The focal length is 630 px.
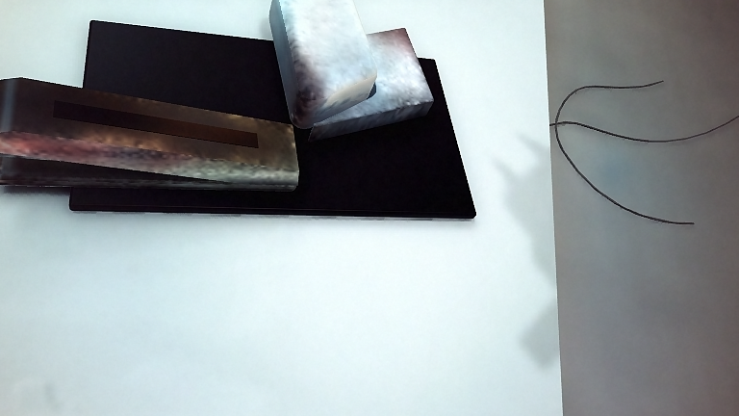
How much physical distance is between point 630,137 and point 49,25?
1555 millimetres

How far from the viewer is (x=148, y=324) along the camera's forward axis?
0.25 m

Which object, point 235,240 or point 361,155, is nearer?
point 235,240

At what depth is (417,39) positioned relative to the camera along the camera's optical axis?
391 mm

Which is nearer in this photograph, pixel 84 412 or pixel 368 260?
pixel 84 412

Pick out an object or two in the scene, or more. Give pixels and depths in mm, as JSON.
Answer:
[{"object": "stapler", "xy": [75, 119], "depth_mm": 242}, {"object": "box", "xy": [399, 82], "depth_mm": 336}]

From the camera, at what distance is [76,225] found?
260 mm

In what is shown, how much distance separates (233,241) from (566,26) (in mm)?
1731

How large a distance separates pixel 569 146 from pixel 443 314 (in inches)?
52.40

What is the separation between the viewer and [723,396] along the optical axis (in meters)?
1.27

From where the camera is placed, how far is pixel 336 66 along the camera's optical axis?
30.8cm

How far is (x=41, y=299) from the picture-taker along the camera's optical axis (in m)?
0.24

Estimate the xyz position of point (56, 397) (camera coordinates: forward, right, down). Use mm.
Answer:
(224, -112, 67)

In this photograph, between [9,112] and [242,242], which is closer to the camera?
[9,112]

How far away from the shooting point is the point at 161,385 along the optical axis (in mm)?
237

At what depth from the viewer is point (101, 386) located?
0.757 feet

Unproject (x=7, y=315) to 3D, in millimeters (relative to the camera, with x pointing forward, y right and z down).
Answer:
(234, -135, 40)

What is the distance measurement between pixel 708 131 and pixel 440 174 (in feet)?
5.50
